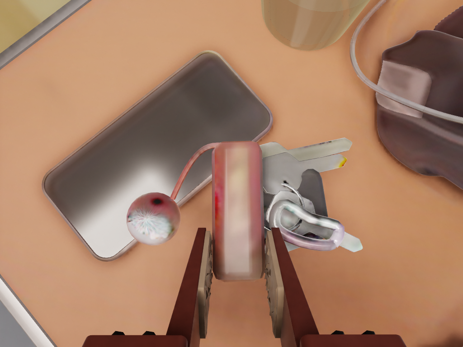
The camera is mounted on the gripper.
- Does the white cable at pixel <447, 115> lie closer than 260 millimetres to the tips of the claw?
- Yes
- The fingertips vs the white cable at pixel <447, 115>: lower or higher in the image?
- Lower
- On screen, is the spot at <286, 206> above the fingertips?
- Yes
